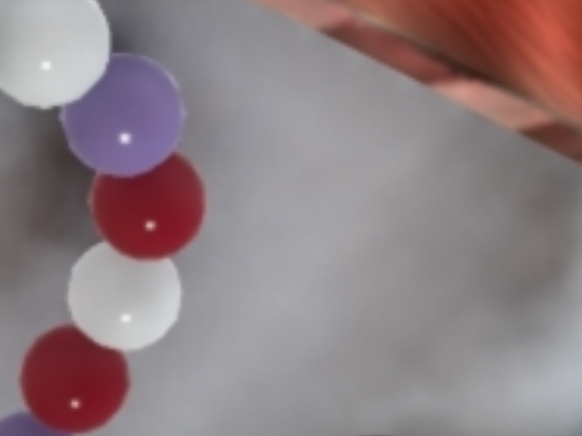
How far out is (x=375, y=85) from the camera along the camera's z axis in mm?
130

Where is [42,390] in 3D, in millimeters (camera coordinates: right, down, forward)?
(-21, 15, 133)

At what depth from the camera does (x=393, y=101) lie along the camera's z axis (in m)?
0.131

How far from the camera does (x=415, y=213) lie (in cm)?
14.0

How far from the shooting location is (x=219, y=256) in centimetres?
14.4

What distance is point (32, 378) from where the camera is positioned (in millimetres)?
133

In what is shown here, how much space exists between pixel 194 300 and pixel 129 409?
0.018 m

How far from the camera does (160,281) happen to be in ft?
0.429

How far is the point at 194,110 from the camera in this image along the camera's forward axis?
5.16 inches

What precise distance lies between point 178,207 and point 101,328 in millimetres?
13

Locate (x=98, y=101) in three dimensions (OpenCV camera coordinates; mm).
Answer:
(-15, -9, 118)

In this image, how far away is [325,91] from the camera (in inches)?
5.13

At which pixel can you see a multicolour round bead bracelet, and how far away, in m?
(42, 23), 0.112 m

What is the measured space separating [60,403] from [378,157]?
3.5cm

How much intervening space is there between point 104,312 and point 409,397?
4.1cm
